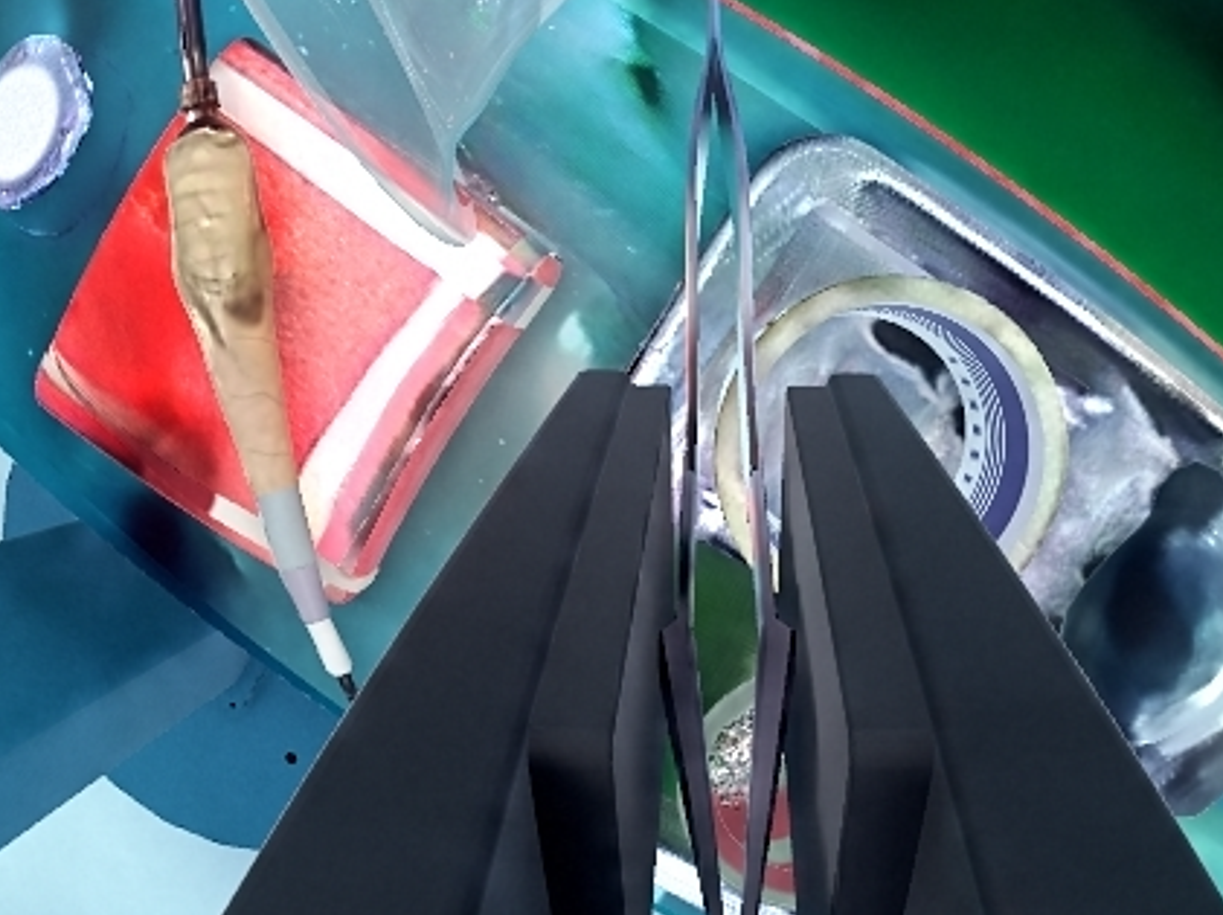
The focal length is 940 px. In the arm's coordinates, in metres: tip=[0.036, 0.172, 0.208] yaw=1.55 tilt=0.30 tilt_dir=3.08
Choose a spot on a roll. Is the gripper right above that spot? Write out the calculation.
Roll: pixel (989, 344)
Where the gripper would land: (714, 405)
Error right in the image ≈ 0.068 m
Error up in the image ≈ 0.020 m
Image right, in the arm's axes = (cos(yaw), sin(yaw)) = (cos(1.55), sin(1.55)) = (0.021, 1.000)
Image up, in the arm's axes = (-sin(yaw), cos(yaw)) = (-1.000, 0.021)
Move = error right × image right + error up × image up = 0.068 × (0.021, 1.000) + 0.020 × (-1.000, 0.021) = (-0.019, 0.068) m
New position = tip + move = (0.036, 0.172) + (-0.019, 0.068) = (0.017, 0.240) m
Distance to move = √((-0.019)² + 0.068²) = 0.071 m
Lined up (within 0.02 m)? 0.071 ≥ 0.02, so no
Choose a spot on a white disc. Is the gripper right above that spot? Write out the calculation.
White disc: pixel (47, 74)
Where the gripper would land: (714, 405)
Error right in the image ≈ -0.267 m
Error up in the image ≈ 0.133 m
Image right, in the arm's axes = (cos(yaw), sin(yaw)) = (cos(1.55), sin(1.55)) = (0.021, 1.000)
Image up, in the arm's axes = (-sin(yaw), cos(yaw)) = (-1.000, 0.021)
Move = error right × image right + error up × image up = -0.267 × (0.021, 1.000) + 0.133 × (-1.000, 0.021) = (-0.139, -0.264) m
New position = tip + move = (0.036, 0.172) + (-0.139, -0.264) = (-0.103, -0.092) m
Distance to move = √((-0.139)² + (-0.264)²) = 0.298 m
Lined up (within 0.02 m)? 0.298 ≥ 0.02, so no
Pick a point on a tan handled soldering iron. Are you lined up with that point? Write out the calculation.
Tan handled soldering iron: pixel (201, 161)
Where the gripper would land: (714, 405)
Error right in the image ≈ -0.148 m
Error up in the image ≈ 0.072 m
Image right, in the arm's axes = (cos(yaw), sin(yaw)) = (cos(1.55), sin(1.55)) = (0.021, 1.000)
Image up, in the arm's axes = (-sin(yaw), cos(yaw)) = (-1.000, 0.021)
Move = error right × image right + error up × image up = -0.148 × (0.021, 1.000) + 0.072 × (-1.000, 0.021) = (-0.075, -0.146) m
New position = tip + move = (0.036, 0.172) + (-0.075, -0.146) = (-0.039, 0.026) m
Distance to move = √((-0.075)² + (-0.146)²) = 0.164 m
Lined up (within 0.02 m)? 0.164 ≥ 0.02, so no
